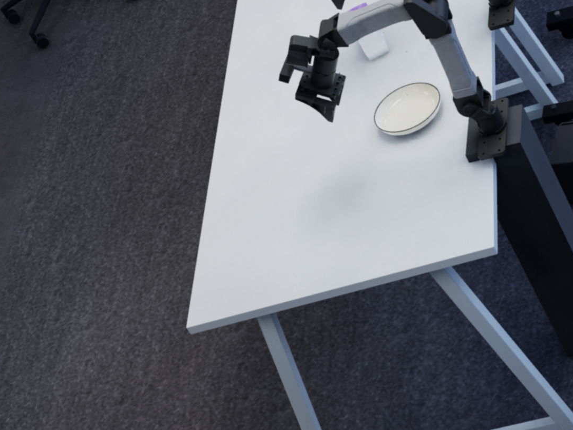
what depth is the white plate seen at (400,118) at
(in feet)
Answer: 15
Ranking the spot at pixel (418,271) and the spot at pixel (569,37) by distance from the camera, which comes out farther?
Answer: spot at pixel (569,37)
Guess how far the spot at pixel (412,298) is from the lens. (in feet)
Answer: 17
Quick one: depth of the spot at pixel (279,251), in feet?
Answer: 15
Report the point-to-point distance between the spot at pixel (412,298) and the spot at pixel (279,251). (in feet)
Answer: 3
